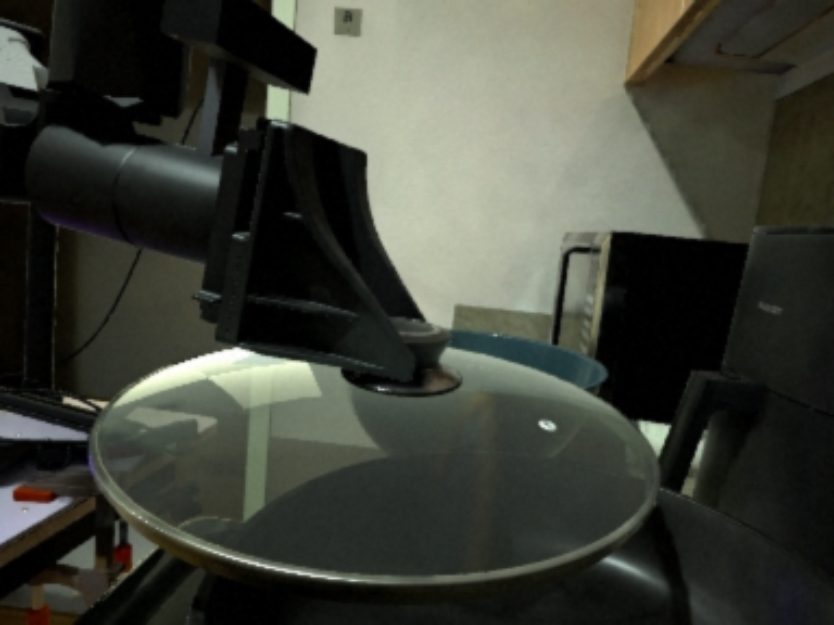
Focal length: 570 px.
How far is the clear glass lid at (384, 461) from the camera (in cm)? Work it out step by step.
Real span ≈ 23.6 cm
Endpoints: (89, 461), (658, 461)
Span in the image = 658 - 89 = 569 px
Distance = focal length · real span / span in the image = 570 · 23.6 / 569 = 23.6 cm
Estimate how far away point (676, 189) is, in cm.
117.9
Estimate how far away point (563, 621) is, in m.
0.291
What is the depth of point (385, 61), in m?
1.156
